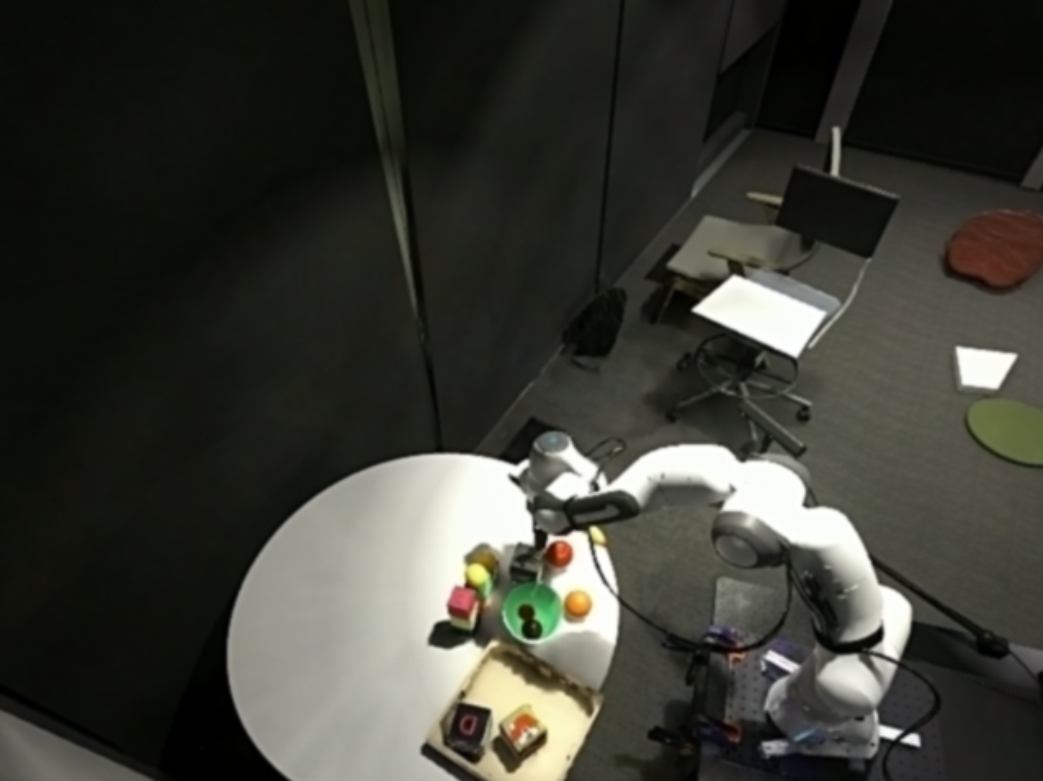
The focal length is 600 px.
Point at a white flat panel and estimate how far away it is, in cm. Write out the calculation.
Pixel: (757, 304)
Endpoints: (714, 292), (810, 335)
Apparent size = √((810 - 714)² + (335 - 292)²) = 105 px
Actual size ≈ 46.4 cm
Depth = focal length · actual size / apparent size = 600 · 46.4 / 105 = 265.1 cm
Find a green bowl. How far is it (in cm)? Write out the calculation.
Pixel: (553, 611)
Endpoints: (511, 633), (554, 589)
Apparent size = √((554 - 511)² + (633 - 589)²) = 62 px
Actual size ≈ 15.1 cm
Depth = focal length · actual size / apparent size = 600 · 15.1 / 62 = 146.1 cm
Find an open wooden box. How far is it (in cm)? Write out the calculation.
Pixel: (568, 711)
Endpoints: (462, 683), (575, 760)
Apparent size = √((575 - 462)² + (760 - 683)²) = 137 px
Actual size ≈ 30.3 cm
Depth = focal length · actual size / apparent size = 600 · 30.3 / 137 = 132.7 cm
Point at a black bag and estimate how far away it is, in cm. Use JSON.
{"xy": [574, 343], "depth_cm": 329.4}
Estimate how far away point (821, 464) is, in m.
2.847
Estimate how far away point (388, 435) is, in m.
2.199
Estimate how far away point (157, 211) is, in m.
1.182
